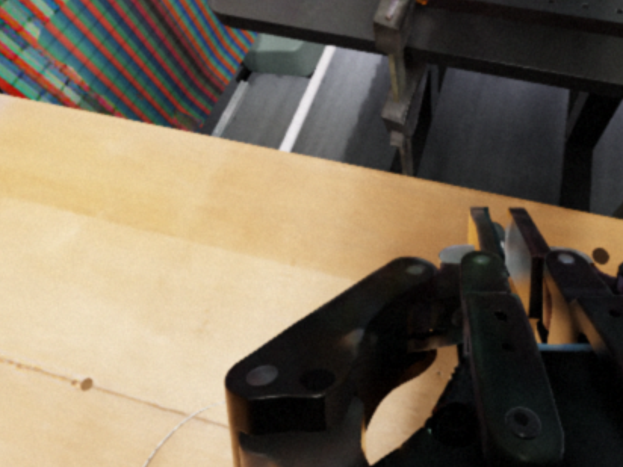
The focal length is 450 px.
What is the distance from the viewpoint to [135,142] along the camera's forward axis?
0.322m

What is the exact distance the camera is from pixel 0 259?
315mm

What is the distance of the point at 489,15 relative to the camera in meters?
0.299

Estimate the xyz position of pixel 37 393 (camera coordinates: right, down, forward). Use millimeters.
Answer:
(-117, 65, 280)

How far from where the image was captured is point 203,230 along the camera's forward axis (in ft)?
0.940

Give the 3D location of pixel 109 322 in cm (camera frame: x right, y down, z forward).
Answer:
(-9.1, 3.5, 28.3)

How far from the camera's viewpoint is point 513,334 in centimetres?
8.8

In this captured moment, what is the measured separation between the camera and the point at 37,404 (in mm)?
278

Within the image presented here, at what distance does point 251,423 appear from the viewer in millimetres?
92

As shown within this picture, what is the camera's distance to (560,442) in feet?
0.221

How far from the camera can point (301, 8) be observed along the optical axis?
1.148 feet

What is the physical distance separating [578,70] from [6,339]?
0.371 m

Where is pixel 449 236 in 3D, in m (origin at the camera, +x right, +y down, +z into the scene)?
(0.083, -0.002, 0.244)
